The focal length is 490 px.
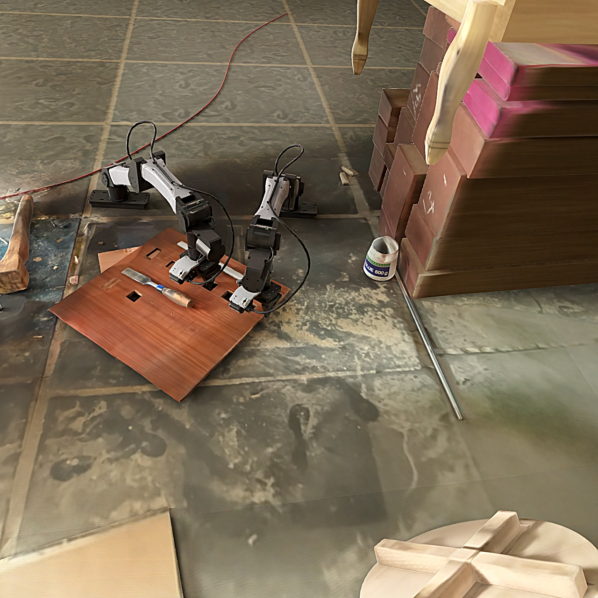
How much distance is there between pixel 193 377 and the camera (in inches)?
48.49

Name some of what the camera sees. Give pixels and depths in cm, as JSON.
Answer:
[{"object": "white glue pot", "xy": [380, 256], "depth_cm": 149.1}, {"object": "wooden mallet", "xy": [13, 258], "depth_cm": 140.8}, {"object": "thin metal rod", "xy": [457, 411], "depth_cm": 124.1}]

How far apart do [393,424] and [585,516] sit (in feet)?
1.502

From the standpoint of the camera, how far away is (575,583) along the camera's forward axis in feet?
2.291

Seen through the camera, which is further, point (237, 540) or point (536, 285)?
point (536, 285)

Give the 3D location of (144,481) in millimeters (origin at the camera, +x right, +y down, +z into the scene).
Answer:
(-338, 400, 1067)

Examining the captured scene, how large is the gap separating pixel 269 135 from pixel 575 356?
1475mm

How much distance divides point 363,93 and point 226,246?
138.3cm

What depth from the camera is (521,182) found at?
1.268 metres

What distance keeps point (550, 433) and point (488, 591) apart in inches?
22.64

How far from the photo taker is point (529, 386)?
4.347ft

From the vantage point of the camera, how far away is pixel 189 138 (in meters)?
2.075

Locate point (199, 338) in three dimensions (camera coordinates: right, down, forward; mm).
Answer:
(-268, 107, 1317)

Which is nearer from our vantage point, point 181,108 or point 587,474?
point 587,474

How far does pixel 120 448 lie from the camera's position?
111.4 centimetres

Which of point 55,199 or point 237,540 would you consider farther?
point 55,199

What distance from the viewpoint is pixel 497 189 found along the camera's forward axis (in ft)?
4.169

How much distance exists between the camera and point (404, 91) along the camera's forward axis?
5.670 feet
